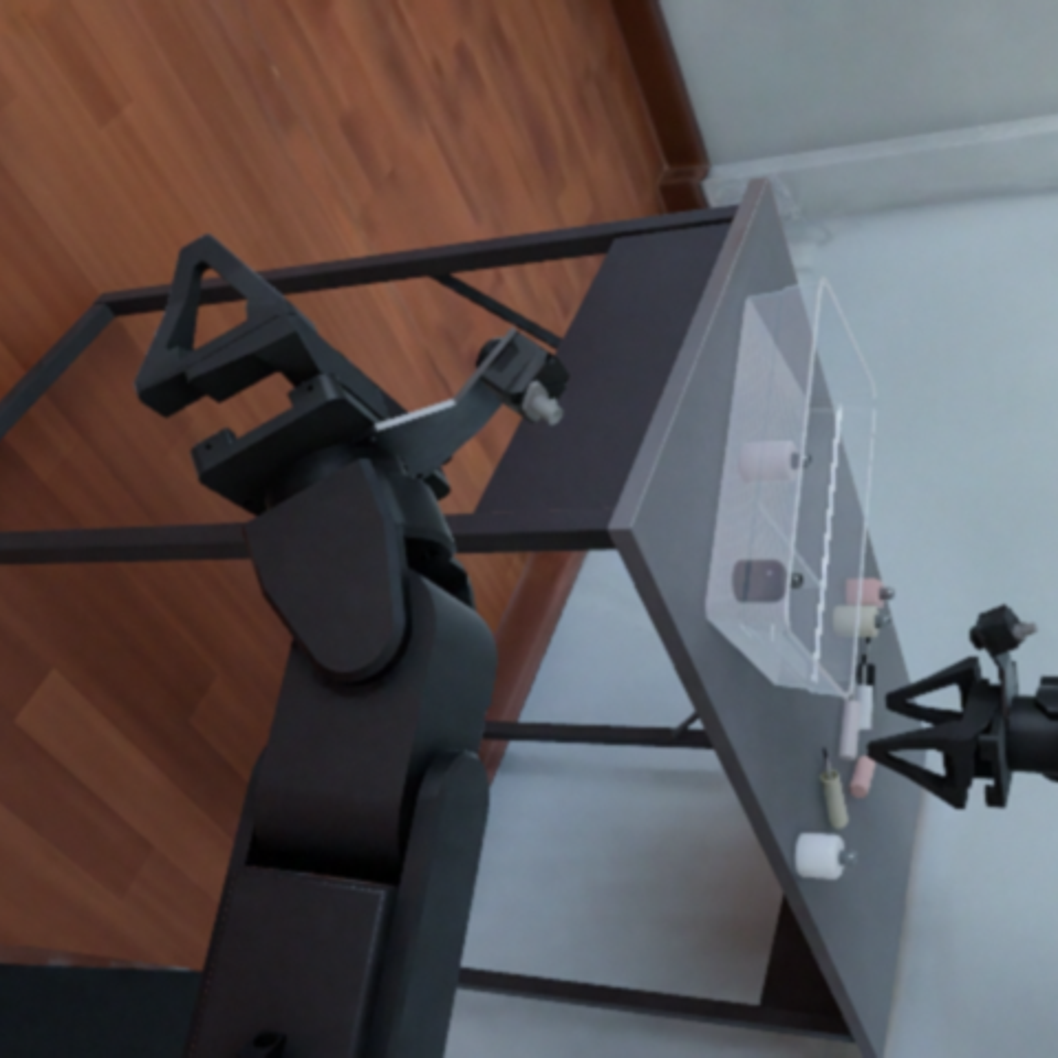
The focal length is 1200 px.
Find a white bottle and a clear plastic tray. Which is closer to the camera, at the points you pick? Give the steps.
White bottle: pixel (829, 862), depth ≈ 97.8 cm
Clear plastic tray: pixel (801, 358), depth ≈ 86.9 cm
Compare the depths: 86.9 < 97.8
Closer: clear plastic tray
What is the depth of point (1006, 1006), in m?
1.30
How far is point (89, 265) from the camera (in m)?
1.24
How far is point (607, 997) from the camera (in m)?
1.35
